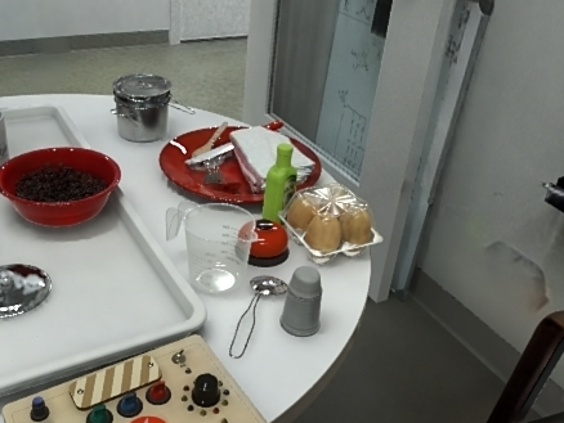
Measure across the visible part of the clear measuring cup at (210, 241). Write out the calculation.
True size ≈ 10.6 cm
Opposite edges: (207, 291), (213, 203)
Size in pixels = √((213 - 207)² + (291 - 203)²) = 88 px
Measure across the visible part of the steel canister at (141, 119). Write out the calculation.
True size ≈ 8.7 cm
Opposite edges: (117, 119), (168, 121)
Size in pixels = √((168 - 117)² + (121 - 119)²) = 51 px
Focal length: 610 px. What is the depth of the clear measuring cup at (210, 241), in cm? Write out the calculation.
Depth = focal length × true size / size in pixels = 610 × 10.6 / 88 = 73.5 cm
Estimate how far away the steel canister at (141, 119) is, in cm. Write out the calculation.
Depth = focal length × true size / size in pixels = 610 × 8.7 / 51 = 104.1 cm
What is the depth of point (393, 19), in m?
1.559
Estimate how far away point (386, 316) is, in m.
1.826
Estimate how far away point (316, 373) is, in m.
0.625
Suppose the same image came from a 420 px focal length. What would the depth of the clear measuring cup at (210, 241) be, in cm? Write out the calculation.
Depth = focal length × true size / size in pixels = 420 × 10.6 / 88 = 50.6 cm
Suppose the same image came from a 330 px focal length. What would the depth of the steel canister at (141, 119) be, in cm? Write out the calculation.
Depth = focal length × true size / size in pixels = 330 × 8.7 / 51 = 56.3 cm
